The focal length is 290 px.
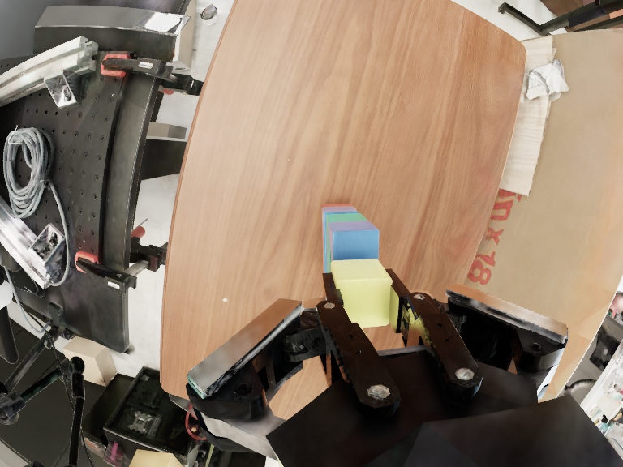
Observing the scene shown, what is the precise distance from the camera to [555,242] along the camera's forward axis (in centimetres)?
22.4

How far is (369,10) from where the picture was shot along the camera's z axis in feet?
0.78

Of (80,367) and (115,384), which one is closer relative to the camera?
(80,367)

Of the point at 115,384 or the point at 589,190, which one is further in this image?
the point at 115,384

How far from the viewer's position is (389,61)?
253mm

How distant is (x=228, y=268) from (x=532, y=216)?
13.23 inches

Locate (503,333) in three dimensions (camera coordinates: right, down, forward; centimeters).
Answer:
(7.6, 4.0, 9.4)

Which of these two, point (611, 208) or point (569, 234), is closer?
point (611, 208)

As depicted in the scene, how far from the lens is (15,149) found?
0.882 ft

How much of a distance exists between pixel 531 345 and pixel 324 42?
290 millimetres

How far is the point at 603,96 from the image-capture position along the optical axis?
168mm

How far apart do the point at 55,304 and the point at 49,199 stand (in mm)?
187

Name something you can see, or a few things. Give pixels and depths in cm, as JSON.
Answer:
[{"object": "coiled grey cable", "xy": [38, 147], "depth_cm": 25.4}, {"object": "crumpled tape", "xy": [540, 76], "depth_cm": 23.9}]

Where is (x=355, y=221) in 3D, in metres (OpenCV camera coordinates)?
(0.030, -0.008, 0.199)

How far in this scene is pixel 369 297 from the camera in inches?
5.70

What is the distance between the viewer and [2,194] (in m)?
0.29

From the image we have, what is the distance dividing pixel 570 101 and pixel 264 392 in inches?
14.91

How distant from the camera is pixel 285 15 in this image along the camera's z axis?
0.24 metres
